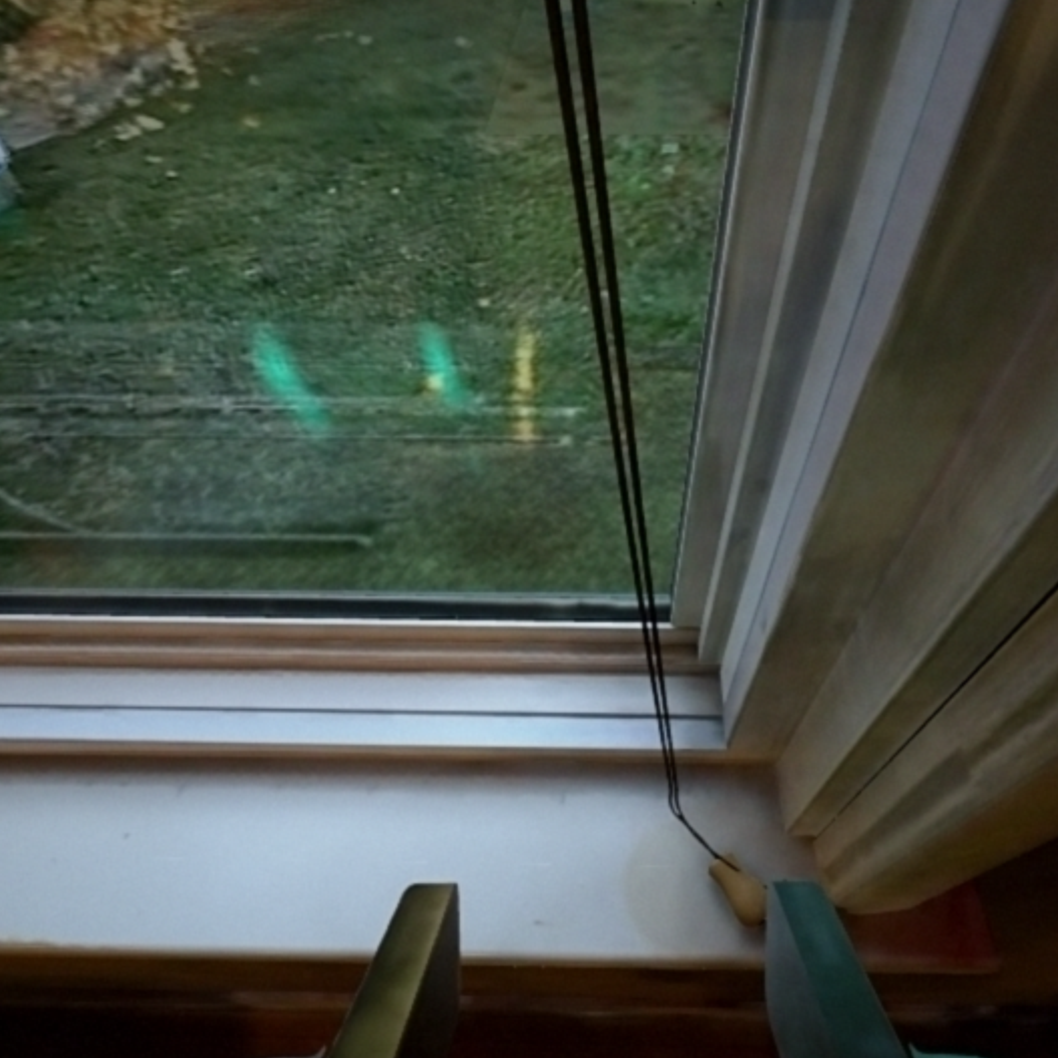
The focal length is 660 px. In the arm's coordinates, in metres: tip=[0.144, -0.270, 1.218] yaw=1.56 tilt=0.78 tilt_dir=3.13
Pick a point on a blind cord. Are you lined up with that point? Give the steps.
Blind cord: pixel (745, 904)
Going straight down, the gripper lands at: (609, 1045)
Gap right in the image ≈ 0.062 m
Gap up in the image ≈ 0.039 m
Image right, in the arm's axes = (cos(yaw), sin(yaw)) = (cos(1.56), sin(1.56)) = (0.011, 1.000)
Image up, in the arm's axes = (-sin(yaw), cos(yaw)) = (-1.000, 0.011)
Move = gap right × image right + gap up × image up = 0.062 × (0.011, 1.000) + 0.039 × (-1.000, 0.011) = (-0.038, 0.062) m
Goal = tip + move = (0.144, -0.270) + (-0.038, 0.062) = (0.106, -0.208) m
Distance to move = √((-0.038)² + 0.062²) = 0.073 m
Lined up (within 0.02 m)? 0.073 ≥ 0.02, so no
